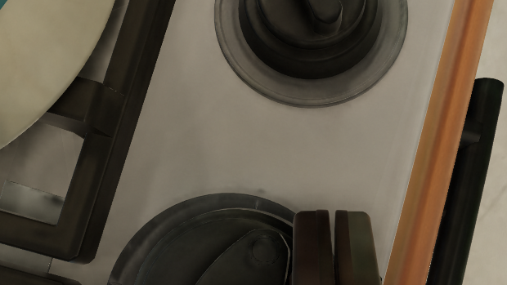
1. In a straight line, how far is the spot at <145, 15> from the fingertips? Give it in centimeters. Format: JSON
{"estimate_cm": 7.4}
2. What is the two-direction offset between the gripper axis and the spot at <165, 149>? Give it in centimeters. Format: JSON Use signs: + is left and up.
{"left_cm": 4.1, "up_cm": 1.0}
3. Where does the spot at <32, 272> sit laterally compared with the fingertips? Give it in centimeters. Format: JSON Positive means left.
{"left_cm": 6.9}
